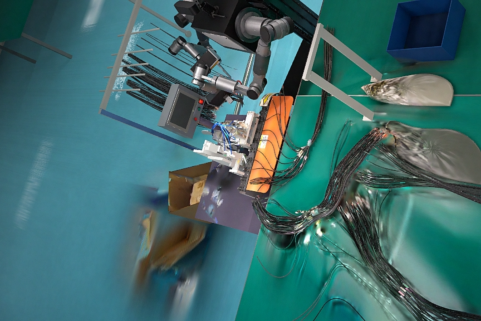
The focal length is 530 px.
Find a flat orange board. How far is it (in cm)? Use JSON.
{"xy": [258, 174], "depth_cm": 261.1}
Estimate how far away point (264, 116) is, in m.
2.70
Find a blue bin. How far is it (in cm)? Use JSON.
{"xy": [413, 33], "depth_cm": 226.9}
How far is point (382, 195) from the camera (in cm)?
212.9
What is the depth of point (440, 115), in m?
2.06
